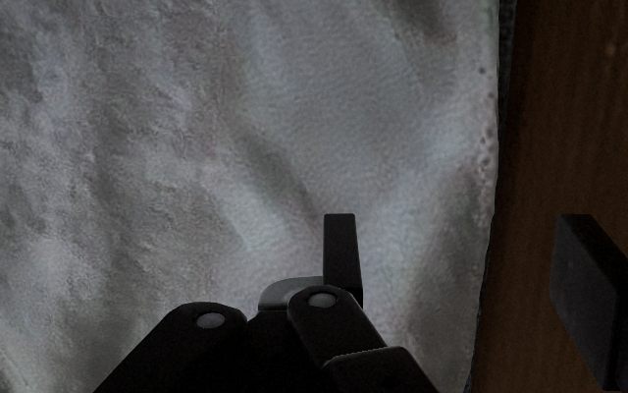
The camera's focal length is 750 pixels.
> how far is the point at (x=94, y=355) off the gripper centerline, left or right, in centimeters? Return JSON. Count right as positive.
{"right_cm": -9.5}
> pointing line of jaws within 4.8 centimeters of the point at (x=411, y=80)
Return JSON.
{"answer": true}
> Estimate the distance between the fingertips and the point at (x=366, y=302). Measure in centimeters. Return JSON.
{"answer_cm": 3.3}
